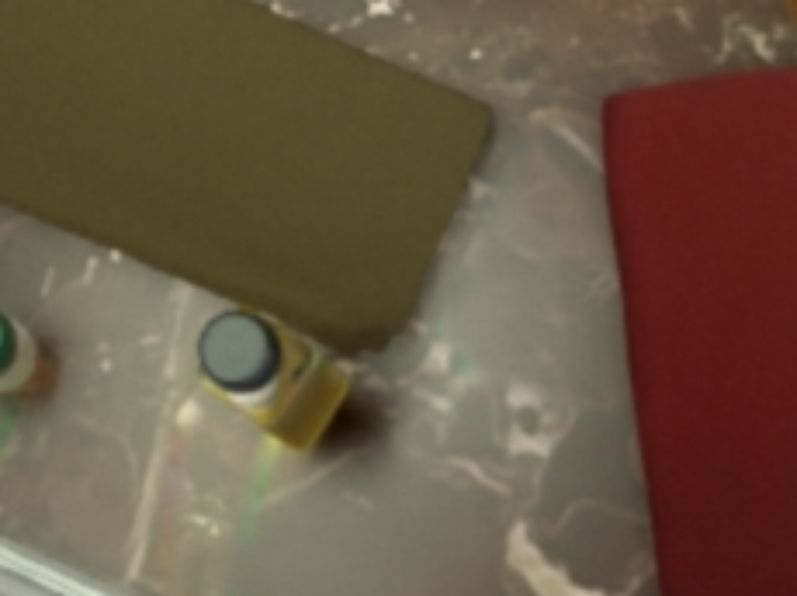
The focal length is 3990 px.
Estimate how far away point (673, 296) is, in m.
1.862
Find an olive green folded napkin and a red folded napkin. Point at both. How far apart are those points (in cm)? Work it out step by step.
Olive green folded napkin: at (303, 195), depth ≈ 190.4 cm
Red folded napkin: at (736, 358), depth ≈ 185.2 cm
Offset in the image plane ≈ 21.1 cm
Depth offset = 190.4 − 185.2 = 5.2 cm
Total distance = √(offset in the image plane² + depth offset²) = √(21.1² + 5.2²) = 21.7 cm
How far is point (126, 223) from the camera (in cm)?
191.1
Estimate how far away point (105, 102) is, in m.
1.929
